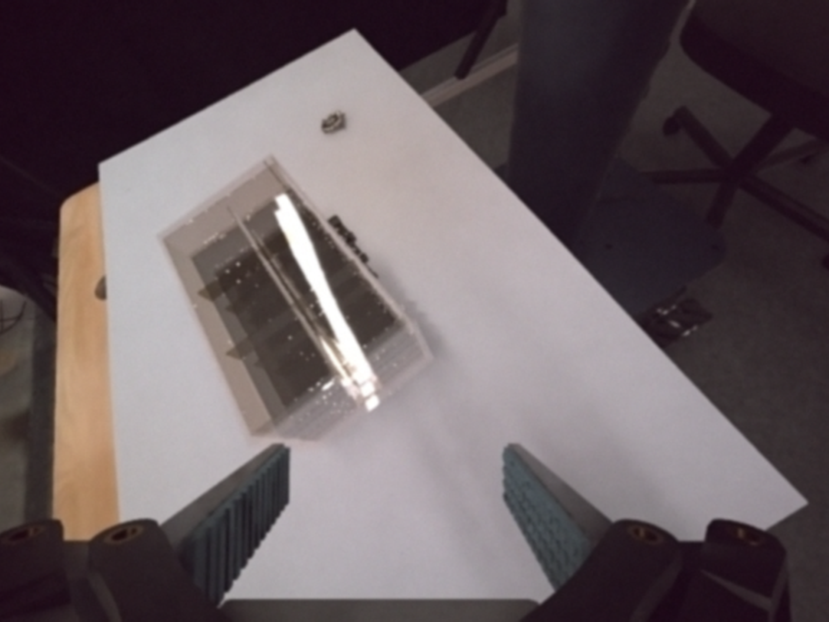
the clear plastic organizer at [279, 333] camera distance = 23.3 centimeters
the clear plastic organizer lateral position vs fingertips = left: 8.6 centimeters
lateral correction for pixel [595, 290] = right: 17.8 centimeters
pixel [595, 290] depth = 30.3 centimeters
